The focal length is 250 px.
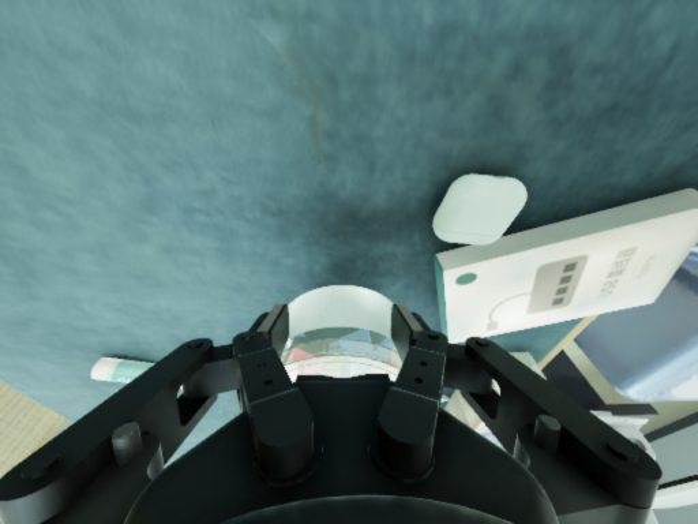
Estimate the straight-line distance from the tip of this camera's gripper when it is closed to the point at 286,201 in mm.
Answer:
94

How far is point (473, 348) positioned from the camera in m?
0.10

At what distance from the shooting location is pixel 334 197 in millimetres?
183

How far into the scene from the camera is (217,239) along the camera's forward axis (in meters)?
0.20

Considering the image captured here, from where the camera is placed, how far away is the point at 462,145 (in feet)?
0.54

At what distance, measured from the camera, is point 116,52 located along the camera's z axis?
128 mm

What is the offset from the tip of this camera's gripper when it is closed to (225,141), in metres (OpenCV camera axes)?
(-0.072, -0.110, 0.005)

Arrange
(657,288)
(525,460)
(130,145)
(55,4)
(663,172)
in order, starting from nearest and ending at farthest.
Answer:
(525,460) < (55,4) < (130,145) < (663,172) < (657,288)

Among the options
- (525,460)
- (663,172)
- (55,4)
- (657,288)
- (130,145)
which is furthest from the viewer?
(657,288)

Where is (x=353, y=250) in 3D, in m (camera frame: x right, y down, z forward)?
(0.004, -0.010, 0.214)

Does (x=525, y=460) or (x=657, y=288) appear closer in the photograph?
(x=525, y=460)

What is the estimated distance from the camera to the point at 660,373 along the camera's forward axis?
0.35 m

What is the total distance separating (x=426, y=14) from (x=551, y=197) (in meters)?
0.15

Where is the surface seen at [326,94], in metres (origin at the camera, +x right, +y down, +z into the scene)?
(-0.013, -0.095, 0.144)

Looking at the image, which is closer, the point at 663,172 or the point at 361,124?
the point at 361,124

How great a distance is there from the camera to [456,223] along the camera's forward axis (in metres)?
0.18

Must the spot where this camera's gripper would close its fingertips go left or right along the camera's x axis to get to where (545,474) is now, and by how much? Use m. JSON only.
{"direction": "right", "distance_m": 0.051}

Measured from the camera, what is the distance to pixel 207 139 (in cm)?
15.6

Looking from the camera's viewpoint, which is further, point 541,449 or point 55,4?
point 55,4

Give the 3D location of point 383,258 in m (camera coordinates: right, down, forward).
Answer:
(0.031, -0.003, 0.221)

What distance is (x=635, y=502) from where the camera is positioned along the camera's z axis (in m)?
0.05

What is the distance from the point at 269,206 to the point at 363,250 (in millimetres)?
83

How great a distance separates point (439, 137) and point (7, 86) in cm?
24.2

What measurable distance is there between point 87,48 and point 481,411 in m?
0.25

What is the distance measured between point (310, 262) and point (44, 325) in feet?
0.94

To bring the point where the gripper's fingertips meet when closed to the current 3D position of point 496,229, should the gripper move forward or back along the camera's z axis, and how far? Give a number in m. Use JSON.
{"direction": "forward", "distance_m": 0.030}

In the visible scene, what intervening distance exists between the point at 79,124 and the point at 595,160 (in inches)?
12.97
